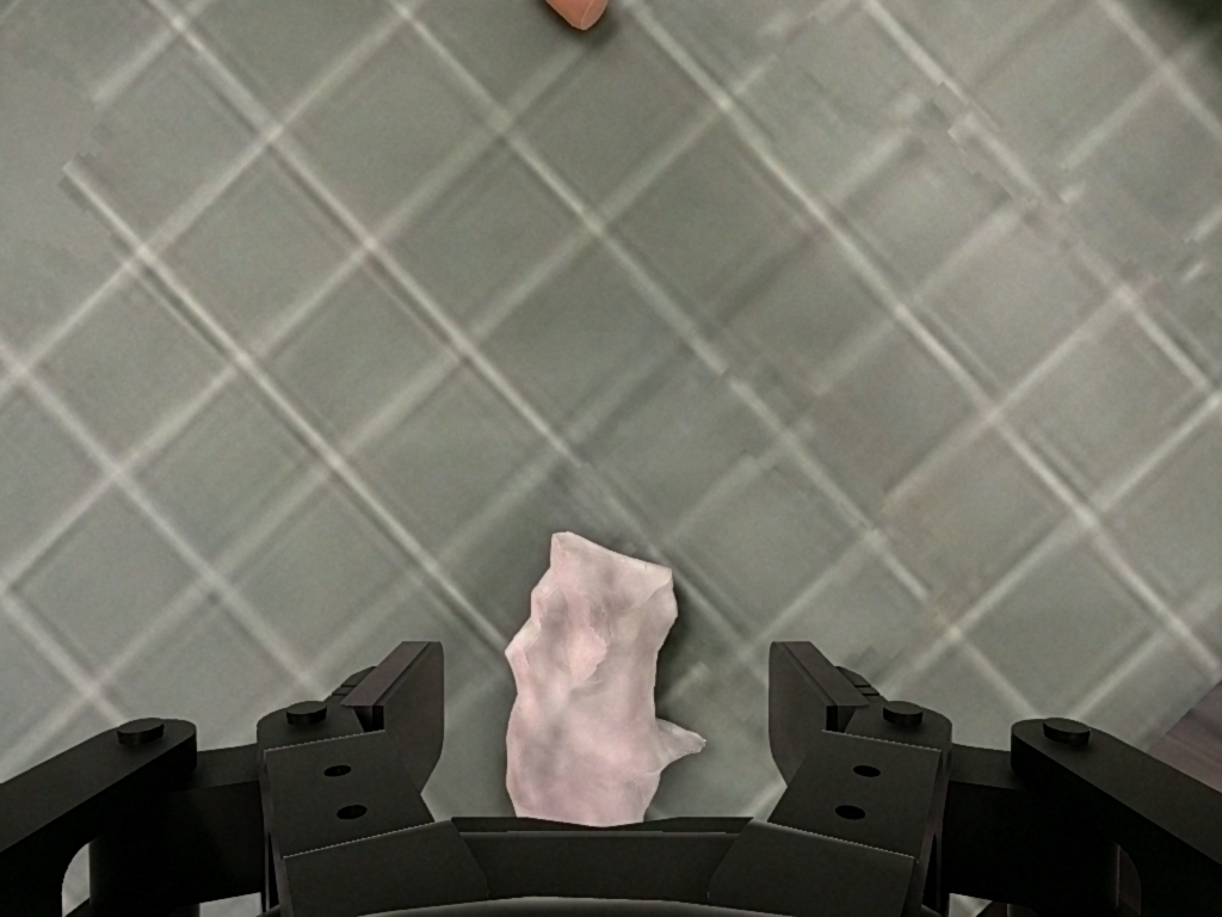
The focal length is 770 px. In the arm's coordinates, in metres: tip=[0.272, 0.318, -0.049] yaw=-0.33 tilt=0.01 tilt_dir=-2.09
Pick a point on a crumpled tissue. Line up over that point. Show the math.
Crumpled tissue: at (597, 598)
Going straight down, the gripper lands at: (607, 638)
Gap right in the picture ≈ -0.002 m
Gap up in the picture ≈ 0.009 m
Picture right, in the arm's axes = (cos(yaw), sin(yaw)) = (cos(-0.33), sin(-0.33)) = (0.946, -0.324)
Picture up, in the arm's axes = (-sin(yaw), cos(yaw)) = (0.324, 0.946)
Move = gap right × picture right + gap up × picture up = -0.002 × (0.946, -0.324) + 0.009 × (0.324, 0.946) = (0.001, 0.009) m
Target = tip + move = (0.272, 0.318) + (0.001, 0.009) = (0.273, 0.327) m
Length of the move = √(0.001² + 0.009²) = 0.009 m
Lined up before moving (within 0.02 m)? 0.009 < 0.02, so yes
